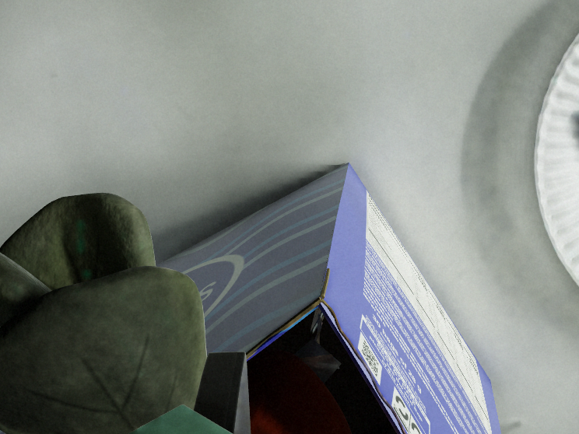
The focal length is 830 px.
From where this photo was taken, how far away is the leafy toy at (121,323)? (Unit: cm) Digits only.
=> 20.1
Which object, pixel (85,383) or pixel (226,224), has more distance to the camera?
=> pixel (226,224)
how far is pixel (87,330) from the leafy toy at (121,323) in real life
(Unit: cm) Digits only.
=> 0.8
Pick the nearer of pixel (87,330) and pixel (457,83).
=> pixel (87,330)
